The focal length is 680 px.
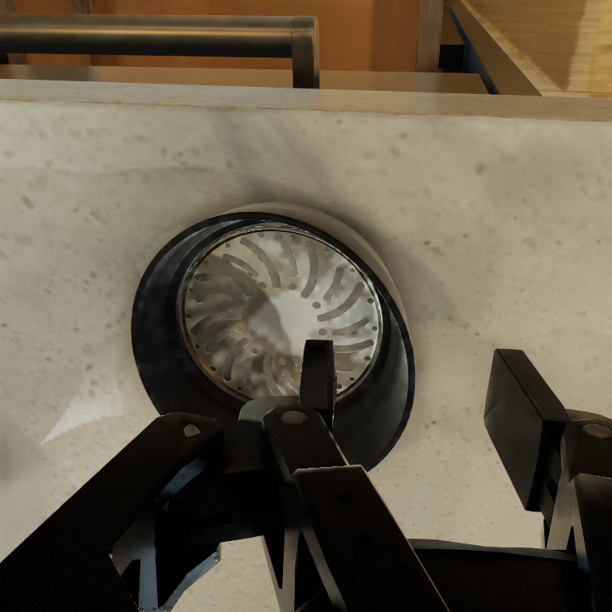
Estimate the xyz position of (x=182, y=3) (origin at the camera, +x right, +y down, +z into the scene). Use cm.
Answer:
(-8.8, -21.5, 48.4)

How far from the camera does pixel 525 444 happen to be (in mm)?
144

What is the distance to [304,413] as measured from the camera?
128 millimetres

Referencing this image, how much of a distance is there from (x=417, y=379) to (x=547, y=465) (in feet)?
0.32

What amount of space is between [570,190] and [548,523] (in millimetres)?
103

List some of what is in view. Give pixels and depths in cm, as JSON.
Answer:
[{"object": "small black bowl", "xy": [357, 412], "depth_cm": 22.5}]

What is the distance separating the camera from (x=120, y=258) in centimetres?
22.8

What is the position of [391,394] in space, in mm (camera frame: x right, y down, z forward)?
(27, 27, 212)

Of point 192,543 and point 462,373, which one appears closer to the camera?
point 192,543

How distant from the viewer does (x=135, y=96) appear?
0.21 metres

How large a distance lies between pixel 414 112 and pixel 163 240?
89mm

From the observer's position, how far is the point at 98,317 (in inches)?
9.47

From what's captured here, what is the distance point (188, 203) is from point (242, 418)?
0.330ft

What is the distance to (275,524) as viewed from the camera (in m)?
0.13

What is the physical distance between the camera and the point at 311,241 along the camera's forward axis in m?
0.21

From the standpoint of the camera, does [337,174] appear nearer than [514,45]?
Yes

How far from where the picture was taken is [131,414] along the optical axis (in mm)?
258

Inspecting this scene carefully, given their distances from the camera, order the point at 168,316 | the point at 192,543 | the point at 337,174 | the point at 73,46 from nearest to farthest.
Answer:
the point at 192,543 → the point at 337,174 → the point at 168,316 → the point at 73,46
